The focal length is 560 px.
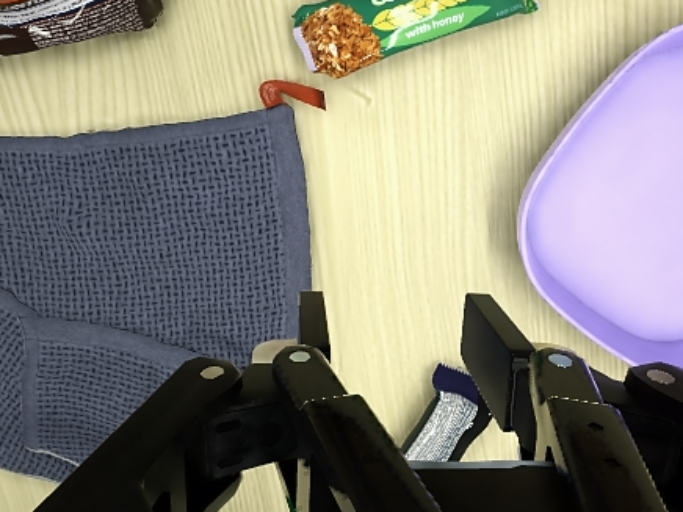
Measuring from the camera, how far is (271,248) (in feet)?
1.07

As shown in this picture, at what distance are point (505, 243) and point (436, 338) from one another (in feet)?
0.24

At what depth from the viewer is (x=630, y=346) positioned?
13.77 inches

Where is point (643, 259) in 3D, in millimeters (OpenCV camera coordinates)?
(179, 1, 347)

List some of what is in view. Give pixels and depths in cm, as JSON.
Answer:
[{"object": "brown wrapped candy bar", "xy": [41, 10], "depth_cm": 25.8}]

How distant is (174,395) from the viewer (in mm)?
105

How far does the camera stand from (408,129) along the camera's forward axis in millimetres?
316

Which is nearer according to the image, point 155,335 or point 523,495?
point 523,495

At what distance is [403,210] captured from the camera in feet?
1.08

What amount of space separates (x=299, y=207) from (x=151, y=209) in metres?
0.09

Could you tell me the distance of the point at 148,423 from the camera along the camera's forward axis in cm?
9.6

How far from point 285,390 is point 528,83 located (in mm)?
265

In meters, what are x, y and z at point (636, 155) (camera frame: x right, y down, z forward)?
(0.168, -0.058, 0.328)

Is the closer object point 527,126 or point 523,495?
point 523,495

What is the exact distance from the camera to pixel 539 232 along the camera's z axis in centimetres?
33.8

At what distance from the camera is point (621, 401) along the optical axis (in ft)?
0.40

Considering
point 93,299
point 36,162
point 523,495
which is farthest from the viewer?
point 93,299

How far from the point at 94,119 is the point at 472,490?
0.28m
